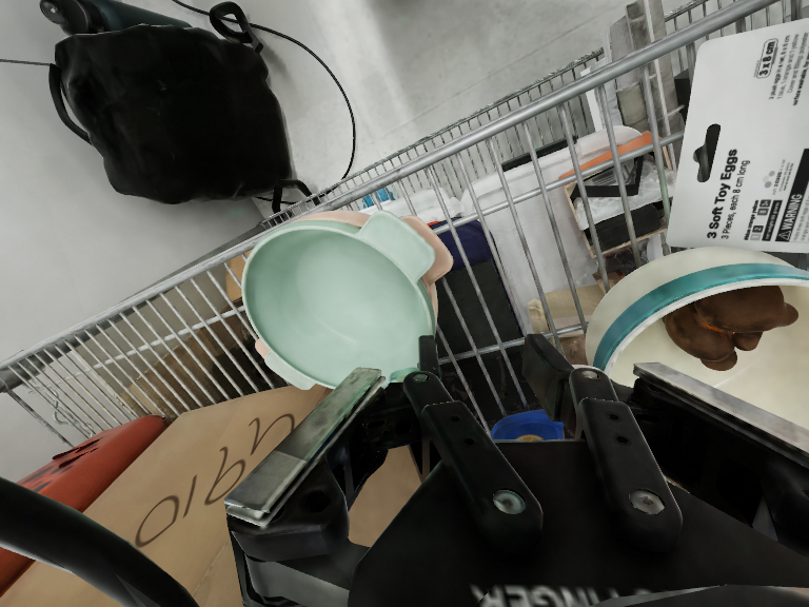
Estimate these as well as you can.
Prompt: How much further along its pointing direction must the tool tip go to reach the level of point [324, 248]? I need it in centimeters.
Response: Depth-wise, along the approach, point [324, 248] lies in front of the fingers by 7.2 cm.

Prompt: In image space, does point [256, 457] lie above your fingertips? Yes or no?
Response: No.

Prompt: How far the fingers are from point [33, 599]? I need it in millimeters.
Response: The gap from the gripper tips to point [33, 599] is around 331 mm.

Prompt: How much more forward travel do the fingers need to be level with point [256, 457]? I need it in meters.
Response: Along the tool axis, point [256, 457] sits beyond the tool tip by 0.055 m.

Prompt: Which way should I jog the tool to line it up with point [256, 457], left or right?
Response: Horizontally, point [256, 457] is offset from the gripper to the left.

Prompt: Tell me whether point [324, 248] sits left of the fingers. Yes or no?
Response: Yes.

